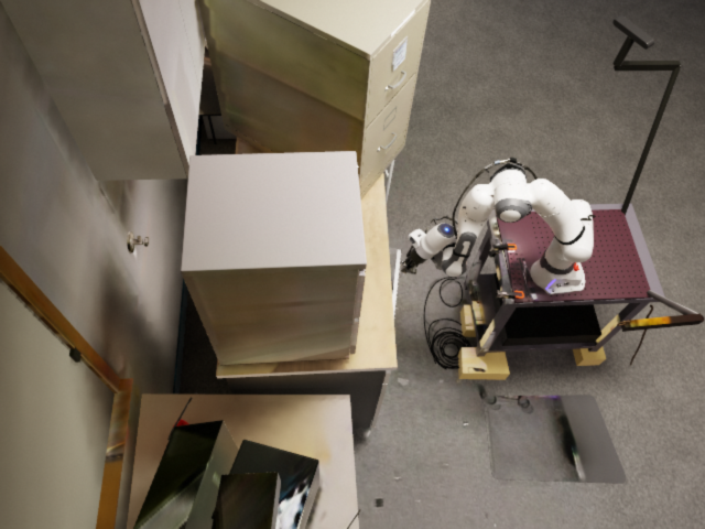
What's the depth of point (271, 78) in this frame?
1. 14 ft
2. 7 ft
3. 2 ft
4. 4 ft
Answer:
2.
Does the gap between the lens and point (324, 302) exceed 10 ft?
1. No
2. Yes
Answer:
1.
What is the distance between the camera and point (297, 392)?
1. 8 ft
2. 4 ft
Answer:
1.
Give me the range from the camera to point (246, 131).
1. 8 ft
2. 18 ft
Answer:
1.
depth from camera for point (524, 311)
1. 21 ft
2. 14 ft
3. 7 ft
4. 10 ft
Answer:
4.
